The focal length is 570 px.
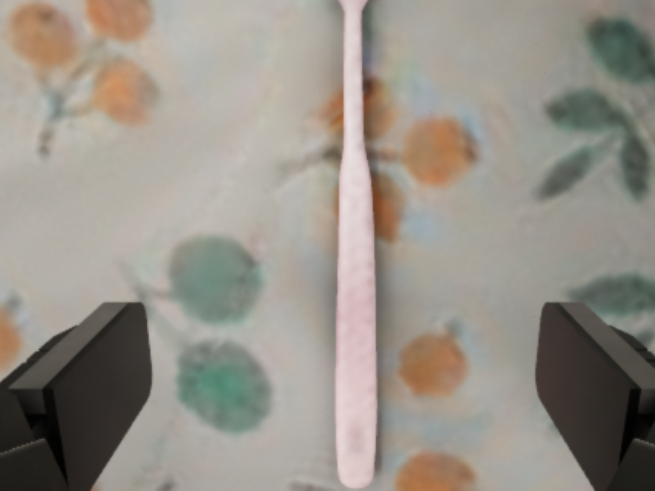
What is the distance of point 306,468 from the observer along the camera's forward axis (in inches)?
8.03

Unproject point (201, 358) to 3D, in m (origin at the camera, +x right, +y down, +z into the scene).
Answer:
(-0.043, 0.038, 0.193)

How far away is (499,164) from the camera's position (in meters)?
0.172

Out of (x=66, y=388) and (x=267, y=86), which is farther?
(x=267, y=86)

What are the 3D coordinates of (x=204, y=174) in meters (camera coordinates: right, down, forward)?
(-0.038, -0.022, 0.176)

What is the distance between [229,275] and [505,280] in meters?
0.090

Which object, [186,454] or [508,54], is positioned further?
[186,454]

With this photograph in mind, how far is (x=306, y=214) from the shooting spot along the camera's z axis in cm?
17.8

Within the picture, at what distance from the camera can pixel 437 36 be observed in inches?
6.39

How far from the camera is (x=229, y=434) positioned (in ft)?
0.660

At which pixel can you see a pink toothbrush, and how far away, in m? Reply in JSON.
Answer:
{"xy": [353, 168], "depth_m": 0.166}

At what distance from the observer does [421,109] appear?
16.8cm

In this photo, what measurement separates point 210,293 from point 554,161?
116mm

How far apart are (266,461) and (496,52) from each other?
0.513ft

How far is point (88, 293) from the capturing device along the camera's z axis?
0.189 metres

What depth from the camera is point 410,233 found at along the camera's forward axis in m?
0.179

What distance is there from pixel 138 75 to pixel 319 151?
2.26 inches

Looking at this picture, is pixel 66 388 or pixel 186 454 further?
pixel 186 454
